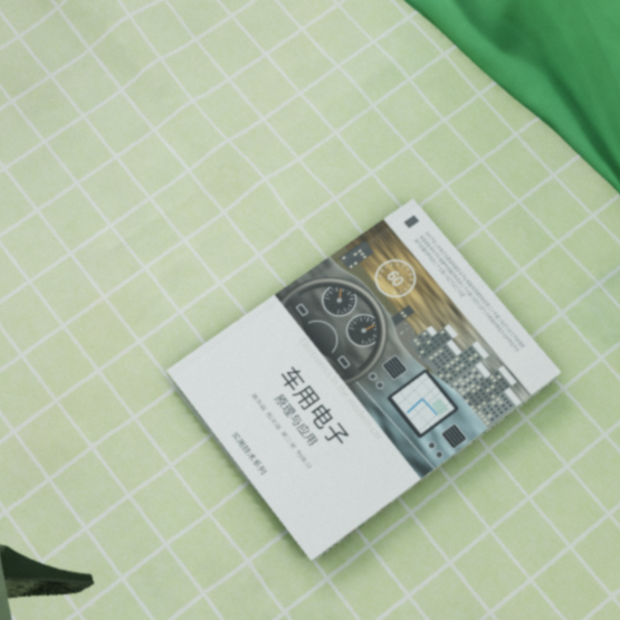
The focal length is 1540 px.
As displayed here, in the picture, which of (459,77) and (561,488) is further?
(459,77)

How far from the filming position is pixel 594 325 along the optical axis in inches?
47.42

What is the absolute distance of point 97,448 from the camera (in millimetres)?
1181

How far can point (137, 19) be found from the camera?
1.308 meters

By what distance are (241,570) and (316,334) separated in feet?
0.614

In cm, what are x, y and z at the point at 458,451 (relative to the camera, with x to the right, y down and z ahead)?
(11.3, 10.8, 116.6)

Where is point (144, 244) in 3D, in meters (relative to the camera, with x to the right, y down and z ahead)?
(-0.132, -0.053, 1.238)

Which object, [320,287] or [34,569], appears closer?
[34,569]

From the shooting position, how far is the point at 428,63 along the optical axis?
1.288 meters

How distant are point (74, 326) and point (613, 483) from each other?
434 mm

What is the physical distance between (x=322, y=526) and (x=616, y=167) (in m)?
0.377

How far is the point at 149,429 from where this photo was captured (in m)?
1.185

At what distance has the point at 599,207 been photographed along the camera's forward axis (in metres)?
1.239

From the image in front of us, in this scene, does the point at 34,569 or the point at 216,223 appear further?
the point at 216,223

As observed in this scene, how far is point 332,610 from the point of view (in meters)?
1.134

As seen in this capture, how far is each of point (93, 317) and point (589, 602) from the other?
439 mm

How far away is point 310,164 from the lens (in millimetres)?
1258
